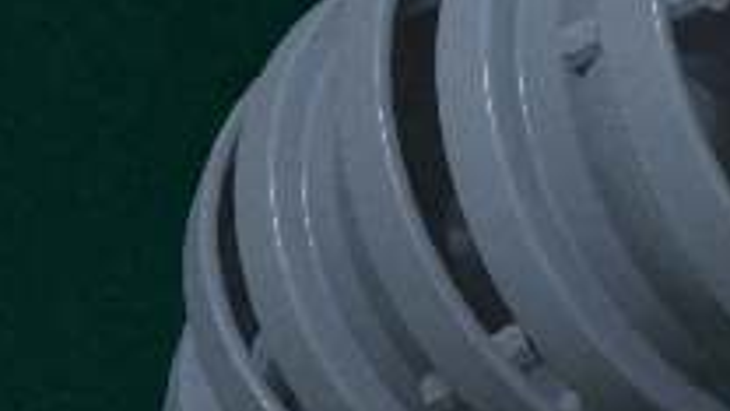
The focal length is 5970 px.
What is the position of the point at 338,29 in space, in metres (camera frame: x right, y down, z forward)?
(-0.002, -0.014, 0.486)

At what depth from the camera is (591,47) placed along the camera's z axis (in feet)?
1.441

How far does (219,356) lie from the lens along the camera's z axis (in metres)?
0.485

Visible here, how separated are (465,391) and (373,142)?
20 mm

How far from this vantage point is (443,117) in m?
0.453

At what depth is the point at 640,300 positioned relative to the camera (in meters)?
0.448

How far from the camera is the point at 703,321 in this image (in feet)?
1.454

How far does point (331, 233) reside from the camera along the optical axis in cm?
47.5

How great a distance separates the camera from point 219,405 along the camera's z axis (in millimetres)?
505

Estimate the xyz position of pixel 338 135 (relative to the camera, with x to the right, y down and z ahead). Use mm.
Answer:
(-2, -5, 463)

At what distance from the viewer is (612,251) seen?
44.7cm

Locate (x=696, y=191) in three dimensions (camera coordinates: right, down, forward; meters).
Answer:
(0.024, -0.001, 0.432)

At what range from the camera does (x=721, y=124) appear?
50.3 centimetres

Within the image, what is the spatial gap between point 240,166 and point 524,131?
0.039 metres
